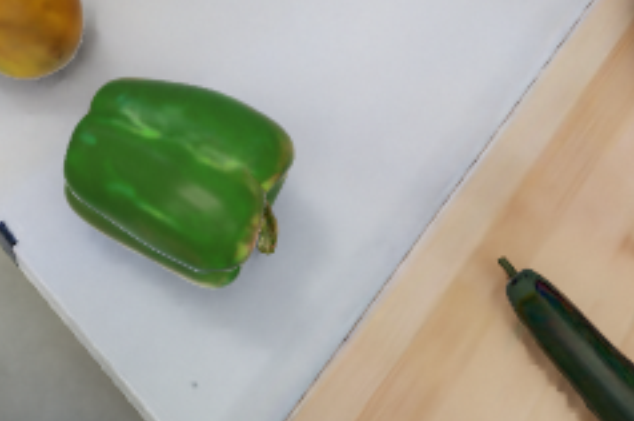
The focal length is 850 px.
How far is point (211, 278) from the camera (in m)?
0.35
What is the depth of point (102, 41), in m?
0.42
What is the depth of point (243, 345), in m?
0.36
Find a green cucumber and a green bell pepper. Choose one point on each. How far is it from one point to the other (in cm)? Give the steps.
Green cucumber: at (632, 411), depth ≈ 31.8 cm
Green bell pepper: at (182, 203), depth ≈ 31.9 cm
Offset across the image ≈ 18.4 cm
Depth offset = 31.9 − 31.8 = 0.1 cm
Distance = √(offset across the image² + depth offset²) = √(18.4² + 0.1²) = 18.4 cm
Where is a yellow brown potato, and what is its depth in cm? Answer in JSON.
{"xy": [25, 35], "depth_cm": 36.7}
